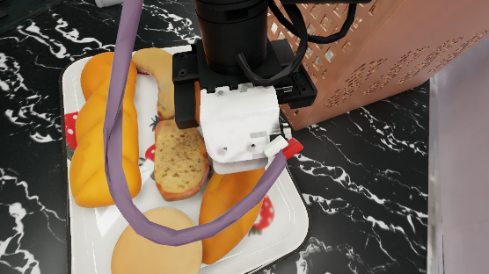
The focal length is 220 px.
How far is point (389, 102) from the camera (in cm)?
42.1
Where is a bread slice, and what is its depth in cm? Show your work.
Location: (187, 153)
Opposite edges: (154, 160), (208, 160)
Size in pixels = 208 - 154 = 54 px
Real size ~ 6.6 cm
Distance from the camera = focal length * real size / size in pixels = 220 * 6.6 / 54 = 26.9 cm
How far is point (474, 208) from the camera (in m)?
0.301
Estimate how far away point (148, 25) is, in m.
0.418
